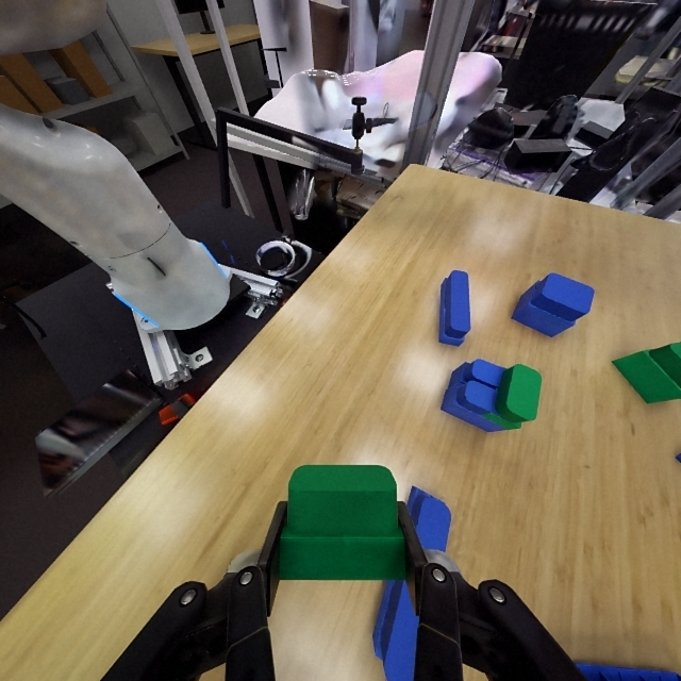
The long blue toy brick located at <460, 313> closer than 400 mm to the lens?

yes

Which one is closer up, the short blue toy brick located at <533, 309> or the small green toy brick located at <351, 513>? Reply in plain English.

That's the small green toy brick.

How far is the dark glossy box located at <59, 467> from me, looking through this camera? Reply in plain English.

Looks like 310 mm.

